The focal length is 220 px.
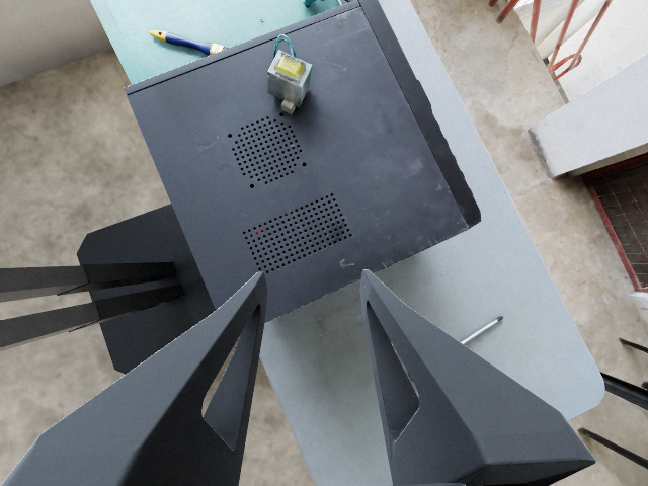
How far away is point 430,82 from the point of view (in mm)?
484

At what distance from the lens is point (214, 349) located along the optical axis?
5.8cm

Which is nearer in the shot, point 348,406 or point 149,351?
point 348,406

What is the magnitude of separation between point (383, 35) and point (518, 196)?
1.348 metres

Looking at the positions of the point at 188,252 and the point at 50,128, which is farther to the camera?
the point at 50,128

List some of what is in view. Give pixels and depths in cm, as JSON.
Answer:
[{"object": "small transformer", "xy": [286, 86], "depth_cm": 26.3}, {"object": "brush", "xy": [166, 35], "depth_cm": 45.3}, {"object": "black computer case", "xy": [233, 204], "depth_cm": 27.8}]

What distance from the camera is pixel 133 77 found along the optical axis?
457 mm

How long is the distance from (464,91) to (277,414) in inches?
78.28

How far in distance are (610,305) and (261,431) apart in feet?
6.305

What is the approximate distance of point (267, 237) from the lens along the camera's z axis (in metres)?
0.276

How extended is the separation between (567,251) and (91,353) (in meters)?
2.500

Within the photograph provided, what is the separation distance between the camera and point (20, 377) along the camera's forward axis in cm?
106.8

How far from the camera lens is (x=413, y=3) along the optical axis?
1.289 meters

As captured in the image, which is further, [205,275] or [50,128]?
[50,128]

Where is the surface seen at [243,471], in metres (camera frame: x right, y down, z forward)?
(-0.386, 1.095, 1.069)

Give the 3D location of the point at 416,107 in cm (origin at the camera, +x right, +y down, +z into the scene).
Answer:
(12.3, -17.9, 29.6)

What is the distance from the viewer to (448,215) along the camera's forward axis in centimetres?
28.7

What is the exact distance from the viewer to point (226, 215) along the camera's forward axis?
0.276 metres
